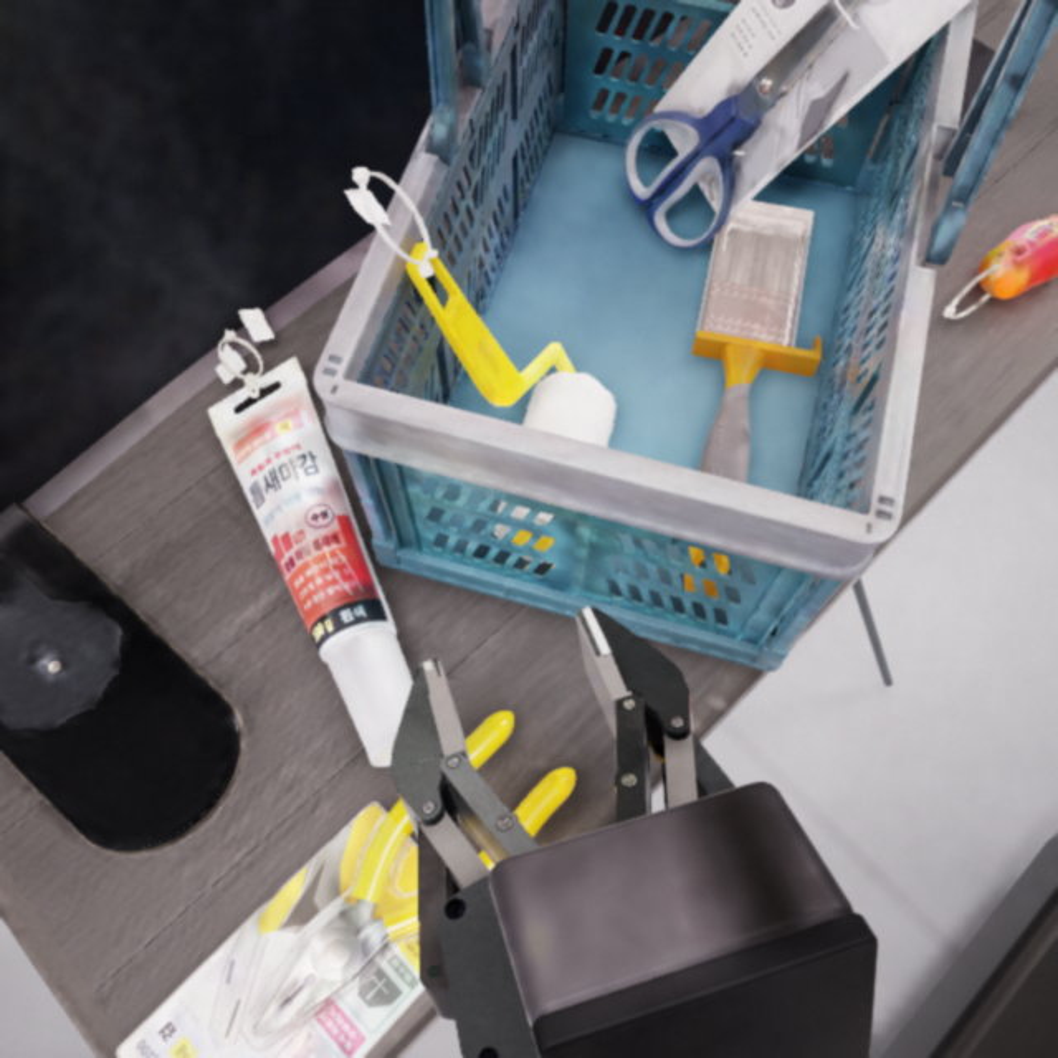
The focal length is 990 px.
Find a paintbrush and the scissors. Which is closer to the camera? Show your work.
Paintbrush: at (743, 275), depth ≈ 51.7 cm
Scissors: at (825, 68), depth ≈ 44.6 cm
Compare the depths: 44.6 < 51.7
Answer: scissors
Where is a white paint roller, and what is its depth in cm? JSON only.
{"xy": [572, 404], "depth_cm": 45.8}
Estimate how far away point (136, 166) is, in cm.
41.3
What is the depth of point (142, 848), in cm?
41.8
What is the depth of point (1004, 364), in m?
0.515
